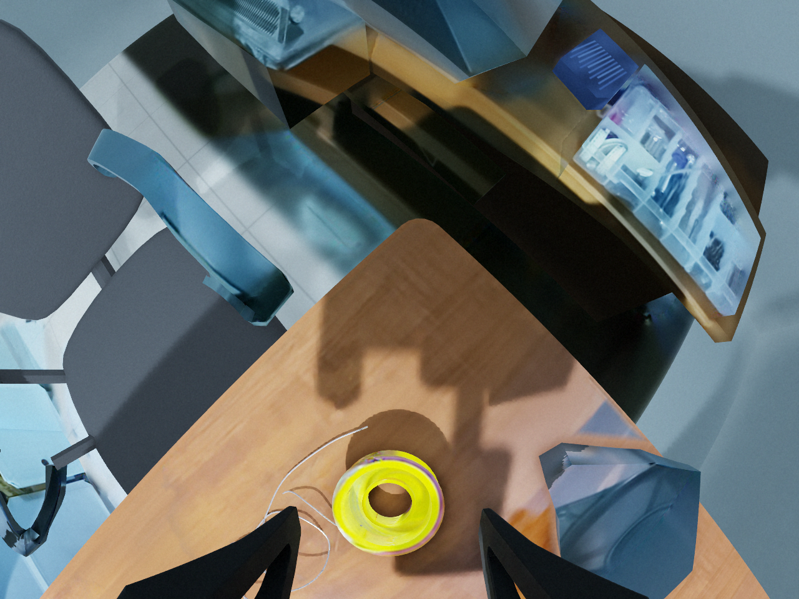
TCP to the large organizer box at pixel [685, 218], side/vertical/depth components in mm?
right: 328 mm, up: 134 mm, forward: 233 mm
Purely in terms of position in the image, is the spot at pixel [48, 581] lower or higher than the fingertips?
lower
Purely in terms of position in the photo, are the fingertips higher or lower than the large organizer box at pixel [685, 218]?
lower
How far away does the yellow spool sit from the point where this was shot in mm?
~155 mm
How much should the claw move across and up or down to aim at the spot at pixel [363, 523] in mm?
left: 13 mm, down: 29 mm
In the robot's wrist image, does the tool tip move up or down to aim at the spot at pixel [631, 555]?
down
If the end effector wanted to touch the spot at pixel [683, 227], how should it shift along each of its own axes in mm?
right: 322 mm, up: 123 mm, forward: 228 mm
